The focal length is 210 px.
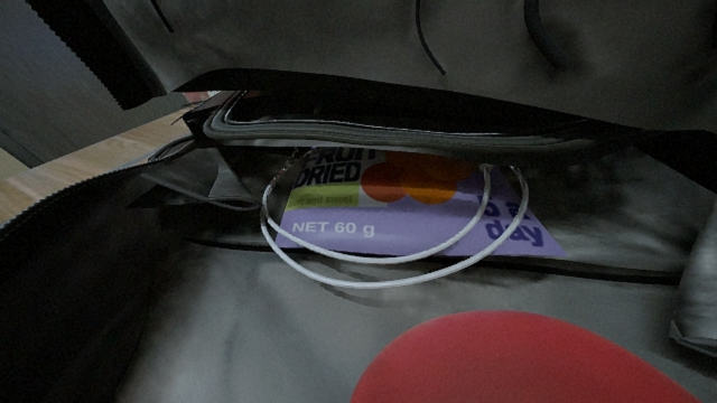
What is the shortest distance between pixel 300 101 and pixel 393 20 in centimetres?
25.2

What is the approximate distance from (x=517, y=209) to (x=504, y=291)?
0.140 ft

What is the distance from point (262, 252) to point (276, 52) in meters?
0.112

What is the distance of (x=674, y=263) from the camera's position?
9.5 centimetres

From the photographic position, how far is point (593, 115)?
2.61 inches

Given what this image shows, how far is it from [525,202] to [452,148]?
63 millimetres

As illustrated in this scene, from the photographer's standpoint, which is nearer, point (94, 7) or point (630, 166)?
point (94, 7)

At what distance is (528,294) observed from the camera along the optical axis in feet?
0.345

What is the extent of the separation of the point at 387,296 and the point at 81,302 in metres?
0.133

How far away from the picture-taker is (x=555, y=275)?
110mm

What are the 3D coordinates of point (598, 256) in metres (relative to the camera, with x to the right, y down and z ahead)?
(0.116, 0.027, 0.102)

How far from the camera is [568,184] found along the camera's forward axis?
0.484 feet

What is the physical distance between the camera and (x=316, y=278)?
0.099 metres

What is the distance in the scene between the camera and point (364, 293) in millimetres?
115

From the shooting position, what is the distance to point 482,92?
0.073 meters

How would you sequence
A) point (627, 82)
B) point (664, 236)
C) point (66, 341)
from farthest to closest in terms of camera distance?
point (664, 236), point (66, 341), point (627, 82)

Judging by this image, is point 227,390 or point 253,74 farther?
point 253,74

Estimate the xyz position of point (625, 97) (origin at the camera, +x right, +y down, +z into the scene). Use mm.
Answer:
(78, -30, 61)

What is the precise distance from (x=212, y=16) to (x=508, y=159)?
5.60 inches

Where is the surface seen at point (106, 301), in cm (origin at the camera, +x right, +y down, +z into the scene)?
(-11.8, 4.7, 9.8)

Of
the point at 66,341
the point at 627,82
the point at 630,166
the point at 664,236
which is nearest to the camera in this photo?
the point at 627,82

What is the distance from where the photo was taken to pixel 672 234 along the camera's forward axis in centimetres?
10.7

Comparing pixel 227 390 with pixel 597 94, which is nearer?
pixel 597 94
